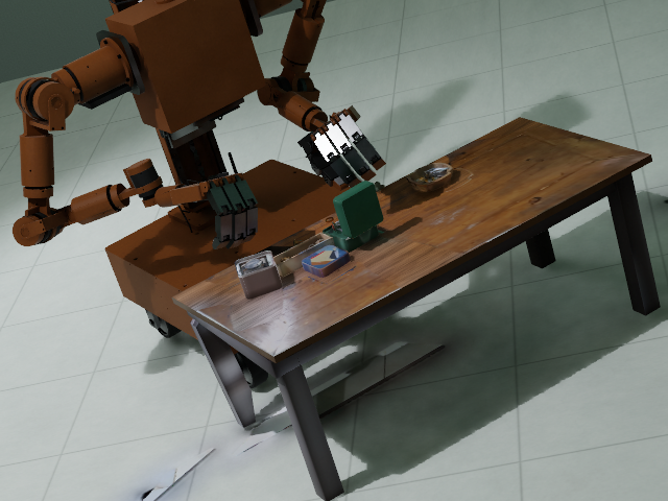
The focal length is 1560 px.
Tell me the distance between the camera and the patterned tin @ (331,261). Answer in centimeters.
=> 360 cm.
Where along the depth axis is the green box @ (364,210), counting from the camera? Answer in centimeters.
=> 361 cm.
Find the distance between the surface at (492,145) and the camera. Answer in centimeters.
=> 398 cm.
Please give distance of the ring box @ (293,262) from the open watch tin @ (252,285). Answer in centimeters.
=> 13 cm.
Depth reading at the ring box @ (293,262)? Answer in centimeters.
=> 365 cm.
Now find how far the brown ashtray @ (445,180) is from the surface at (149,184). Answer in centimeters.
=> 72 cm.
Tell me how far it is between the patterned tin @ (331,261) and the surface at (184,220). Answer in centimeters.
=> 84 cm.
